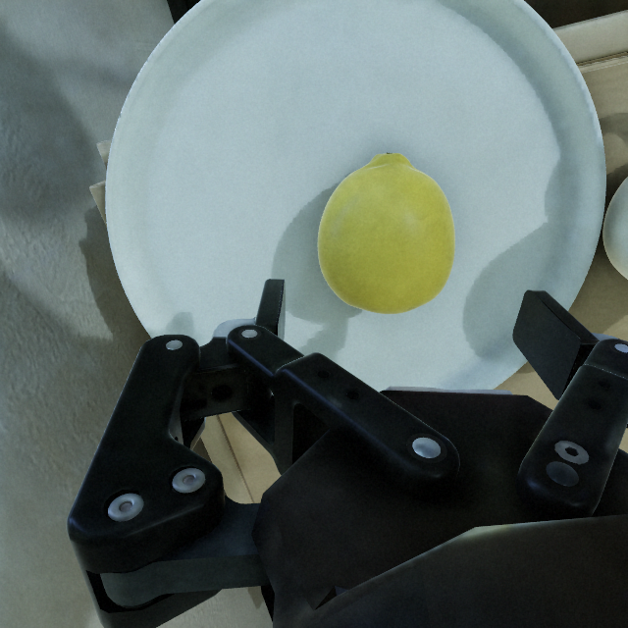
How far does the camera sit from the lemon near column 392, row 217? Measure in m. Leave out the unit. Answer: 0.188
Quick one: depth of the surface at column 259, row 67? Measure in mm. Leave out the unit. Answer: 212
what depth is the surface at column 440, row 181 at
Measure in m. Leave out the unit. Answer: 0.235
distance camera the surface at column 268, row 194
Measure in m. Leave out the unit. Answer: 0.240
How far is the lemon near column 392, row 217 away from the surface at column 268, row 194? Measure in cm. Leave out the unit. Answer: 8.3
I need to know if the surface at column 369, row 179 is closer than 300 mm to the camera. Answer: Yep.
